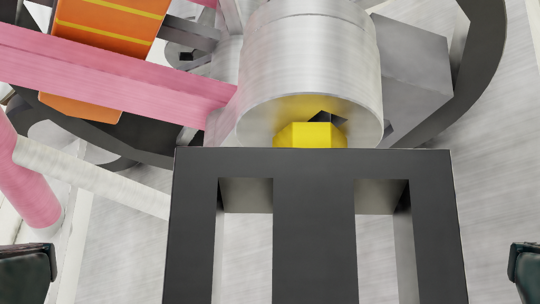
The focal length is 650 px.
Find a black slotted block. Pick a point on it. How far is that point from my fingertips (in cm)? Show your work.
Where the fingertips would meet: pixel (282, 257), depth ~ 9.6 cm
Black slotted block: pixel (331, 177), depth ~ 10.6 cm
Forward = object depth - fingertip depth = 10.6 - 9.6 = 1.0 cm
Right of the fingertips ~ 0.8 cm
Down from the fingertips ~ -1.2 cm
Distance = sqrt(forward**2 + right**2 + down**2) = sqrt(1.0**2 + 0.8**2 + (-1.2)**2) = 1.8 cm
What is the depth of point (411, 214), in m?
0.103
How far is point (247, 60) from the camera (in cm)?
11.7
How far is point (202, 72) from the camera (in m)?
0.180
